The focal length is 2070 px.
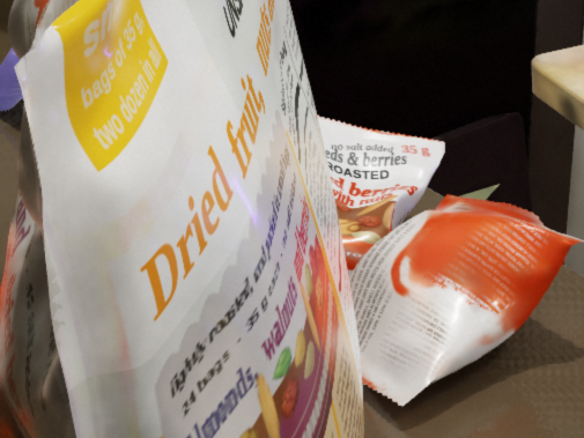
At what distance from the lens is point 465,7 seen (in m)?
1.936

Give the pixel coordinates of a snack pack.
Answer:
(405,295)

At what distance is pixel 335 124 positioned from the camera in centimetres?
88.8

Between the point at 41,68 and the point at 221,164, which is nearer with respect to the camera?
the point at 41,68

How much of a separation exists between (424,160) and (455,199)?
0.136ft

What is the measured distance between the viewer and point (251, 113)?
1.793 ft

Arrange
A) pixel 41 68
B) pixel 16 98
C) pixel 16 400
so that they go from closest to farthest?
pixel 41 68, pixel 16 400, pixel 16 98

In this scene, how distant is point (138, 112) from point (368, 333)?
34.2cm

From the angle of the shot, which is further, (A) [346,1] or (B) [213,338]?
(A) [346,1]

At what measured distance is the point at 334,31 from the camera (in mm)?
1846

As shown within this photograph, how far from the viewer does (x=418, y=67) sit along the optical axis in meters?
1.929

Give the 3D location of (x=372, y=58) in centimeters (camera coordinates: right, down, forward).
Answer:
(7.4, -14.7, 188.8)

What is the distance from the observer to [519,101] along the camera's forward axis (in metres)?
2.034

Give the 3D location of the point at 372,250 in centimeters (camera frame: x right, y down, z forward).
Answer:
(3.2, 1.2, 80.7)

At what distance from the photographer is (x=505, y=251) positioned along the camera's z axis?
792 millimetres

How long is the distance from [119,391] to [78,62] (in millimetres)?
80

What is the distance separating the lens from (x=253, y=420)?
1.724ft

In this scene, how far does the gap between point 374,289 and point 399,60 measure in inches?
44.32
